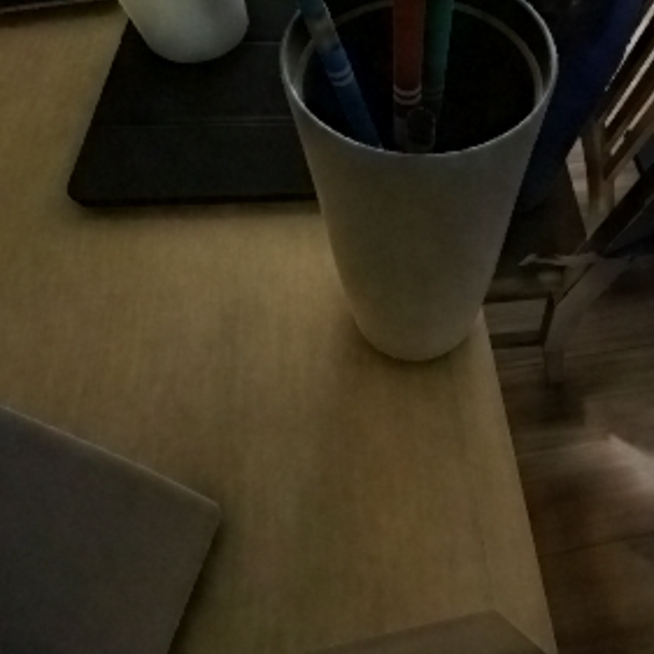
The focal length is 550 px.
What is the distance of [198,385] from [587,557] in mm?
879

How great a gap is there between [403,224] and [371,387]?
0.16 meters

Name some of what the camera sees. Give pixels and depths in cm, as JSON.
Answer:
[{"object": "blue pencil", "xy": [313, 19], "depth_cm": 14.3}]

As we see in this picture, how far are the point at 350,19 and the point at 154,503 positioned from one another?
0.17m

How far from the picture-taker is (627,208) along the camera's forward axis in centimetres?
44.9

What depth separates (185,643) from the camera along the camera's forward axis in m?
0.29

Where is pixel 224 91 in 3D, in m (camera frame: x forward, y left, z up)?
(0.371, 0.066, 0.167)

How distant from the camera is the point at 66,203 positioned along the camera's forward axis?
0.37 meters

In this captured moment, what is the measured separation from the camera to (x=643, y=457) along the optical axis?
98.2 cm

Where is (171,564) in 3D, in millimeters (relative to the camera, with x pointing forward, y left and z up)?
(253, 50, -78)

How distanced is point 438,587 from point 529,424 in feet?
2.71

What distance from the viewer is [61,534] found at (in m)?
0.17

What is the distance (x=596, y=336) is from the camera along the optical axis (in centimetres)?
105.5

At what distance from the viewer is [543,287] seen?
620 mm

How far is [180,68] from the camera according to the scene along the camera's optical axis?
0.38m
